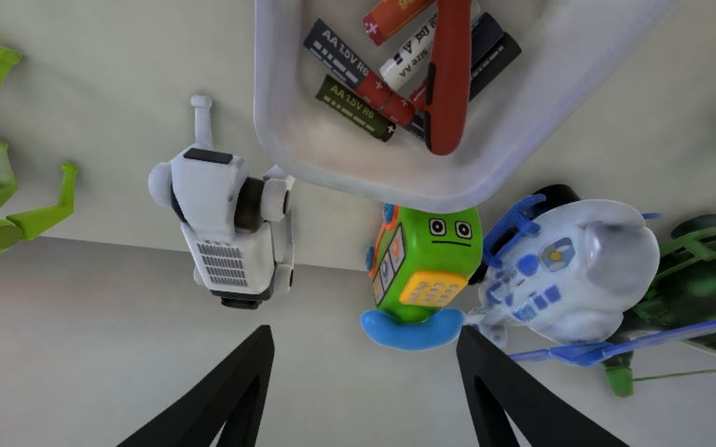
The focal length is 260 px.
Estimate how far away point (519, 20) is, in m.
0.13
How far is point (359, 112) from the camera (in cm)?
14.8
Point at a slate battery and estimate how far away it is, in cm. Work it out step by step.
Location: (360, 82)
Opposite edges: (336, 75), (356, 55)
Size in pixels = sqrt((356 - 336)^2 + (75 - 55)^2) = 28 px
Physical size ≈ 1.4 cm
Depth = focal length * physical size / size in pixels = 260 * 1.4 / 28 = 13.0 cm
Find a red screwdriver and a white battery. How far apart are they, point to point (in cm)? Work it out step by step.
Red screwdriver: at (450, 26), depth ≈ 10.8 cm
White battery: at (415, 52), depth ≈ 12.7 cm
Offset across the image ≈ 1.0 cm
Depth offset = 12.7 - 10.8 = 1.9 cm
Distance = sqrt(offset across the image^2 + depth offset^2) = sqrt(1.0^2 + 1.9^2) = 2.1 cm
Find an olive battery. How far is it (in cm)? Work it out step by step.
Location: (331, 90)
Opposite edges: (319, 84), (393, 134)
Size in pixels = sqrt((393 - 319)^2 + (134 - 84)^2) = 89 px
Physical size ≈ 4.9 cm
Depth = focal length * physical size / size in pixels = 260 * 4.9 / 89 = 14.3 cm
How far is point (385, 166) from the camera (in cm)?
15.3
